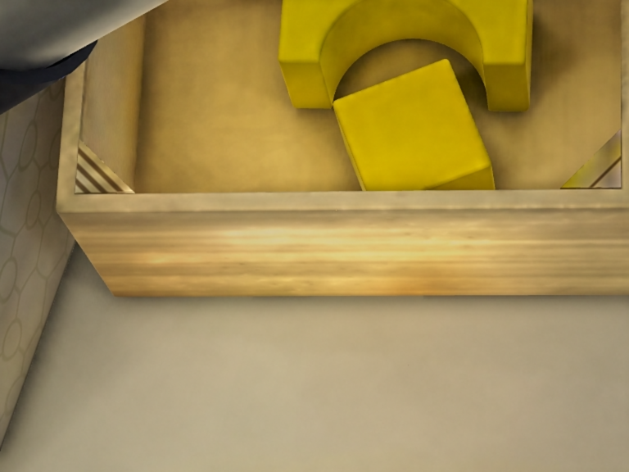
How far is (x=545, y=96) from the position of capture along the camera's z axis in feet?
1.918

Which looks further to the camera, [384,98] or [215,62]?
[215,62]

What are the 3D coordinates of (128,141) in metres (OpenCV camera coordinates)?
(-0.047, -0.024, 0.582)

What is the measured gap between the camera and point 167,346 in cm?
57.7

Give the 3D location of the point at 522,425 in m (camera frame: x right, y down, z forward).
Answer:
(0.050, 0.046, 0.560)

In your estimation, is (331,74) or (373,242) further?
(331,74)

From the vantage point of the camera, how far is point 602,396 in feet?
1.836

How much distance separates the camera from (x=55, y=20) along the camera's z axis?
0.218 m

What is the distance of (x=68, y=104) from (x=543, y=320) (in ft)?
0.420

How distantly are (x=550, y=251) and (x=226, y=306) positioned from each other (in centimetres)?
8.8

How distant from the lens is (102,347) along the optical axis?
57.9cm

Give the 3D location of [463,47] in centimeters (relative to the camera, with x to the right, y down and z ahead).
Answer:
(3.8, -4.7, 58.3)

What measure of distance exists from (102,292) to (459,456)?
9.9 cm

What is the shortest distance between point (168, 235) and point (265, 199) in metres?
0.030

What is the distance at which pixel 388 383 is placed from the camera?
1.861 feet

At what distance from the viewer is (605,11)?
0.590 metres

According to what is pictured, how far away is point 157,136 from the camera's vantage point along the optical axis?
1.947 ft

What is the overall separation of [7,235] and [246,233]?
0.055 metres

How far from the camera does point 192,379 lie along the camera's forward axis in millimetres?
574

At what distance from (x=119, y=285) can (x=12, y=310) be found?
0.102 feet

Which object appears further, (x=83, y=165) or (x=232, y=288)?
(x=232, y=288)
